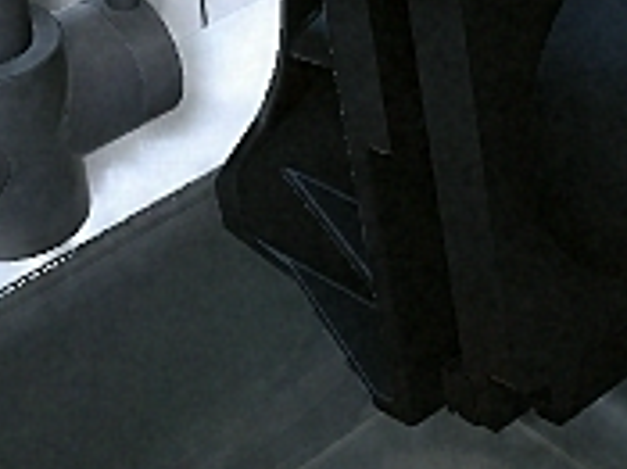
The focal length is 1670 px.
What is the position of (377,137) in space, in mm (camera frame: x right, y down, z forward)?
(9, -14, 241)

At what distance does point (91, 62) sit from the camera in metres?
0.361

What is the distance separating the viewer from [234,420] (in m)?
0.398

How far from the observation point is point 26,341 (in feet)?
1.159

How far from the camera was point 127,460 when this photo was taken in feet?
1.250

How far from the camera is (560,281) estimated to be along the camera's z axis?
246 millimetres

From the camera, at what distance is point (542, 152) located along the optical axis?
0.231 m

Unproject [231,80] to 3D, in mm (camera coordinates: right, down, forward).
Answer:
(-21, -39, 419)

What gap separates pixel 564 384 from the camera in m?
0.254

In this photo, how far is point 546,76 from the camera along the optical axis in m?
0.228

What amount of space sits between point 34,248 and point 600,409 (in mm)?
140

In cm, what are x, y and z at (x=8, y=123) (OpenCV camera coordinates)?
(-6.4, -2.3, 34.6)

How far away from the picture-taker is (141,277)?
14.51 inches
